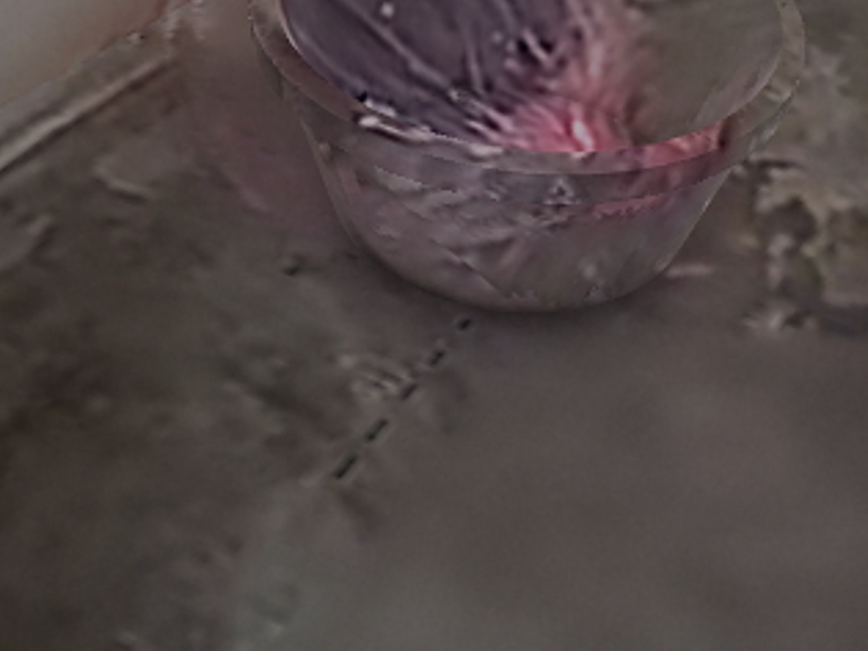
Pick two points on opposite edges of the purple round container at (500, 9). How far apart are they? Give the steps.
Real size ≈ 16.2 cm
Opposite edges: (272, 89), (795, 89)
Size in pixels = 795 - 272 = 523 px
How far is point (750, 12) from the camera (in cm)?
63.8
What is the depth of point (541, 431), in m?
0.569
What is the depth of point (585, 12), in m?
0.686
